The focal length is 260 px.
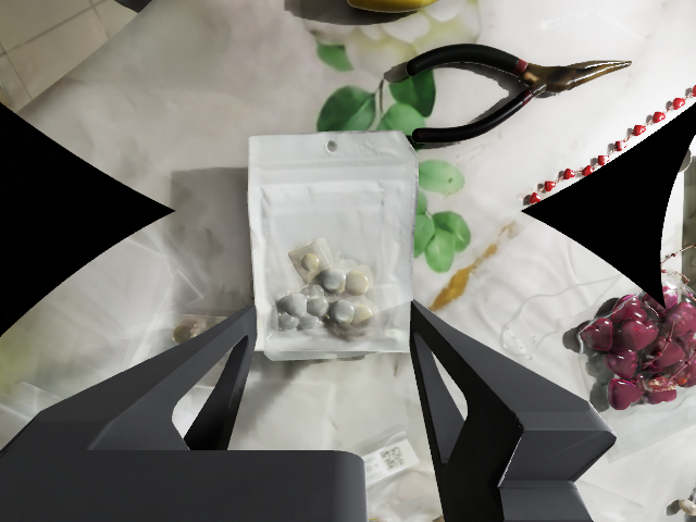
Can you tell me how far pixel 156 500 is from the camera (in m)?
0.044

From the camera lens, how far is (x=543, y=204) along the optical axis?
1.4cm

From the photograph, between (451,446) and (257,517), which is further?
(451,446)

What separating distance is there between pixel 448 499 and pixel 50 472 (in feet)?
0.329

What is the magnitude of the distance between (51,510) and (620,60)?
25.9 cm

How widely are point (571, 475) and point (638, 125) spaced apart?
0.181 metres

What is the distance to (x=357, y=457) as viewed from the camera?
1.94 inches

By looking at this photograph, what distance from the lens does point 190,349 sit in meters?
0.082

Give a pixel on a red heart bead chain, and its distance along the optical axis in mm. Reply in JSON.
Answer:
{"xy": [589, 170], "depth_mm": 143}

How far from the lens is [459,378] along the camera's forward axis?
7.3cm

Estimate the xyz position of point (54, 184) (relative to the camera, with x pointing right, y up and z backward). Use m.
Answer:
(-0.015, 0.004, -0.013)

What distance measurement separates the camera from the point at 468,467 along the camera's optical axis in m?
0.070

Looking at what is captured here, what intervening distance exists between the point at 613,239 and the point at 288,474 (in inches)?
2.21

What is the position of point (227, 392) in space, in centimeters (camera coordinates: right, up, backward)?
(-4.8, -5.3, -10.5)

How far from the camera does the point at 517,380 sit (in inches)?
2.43

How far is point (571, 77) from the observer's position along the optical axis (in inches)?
5.28

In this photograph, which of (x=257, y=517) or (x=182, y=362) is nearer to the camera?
(x=257, y=517)
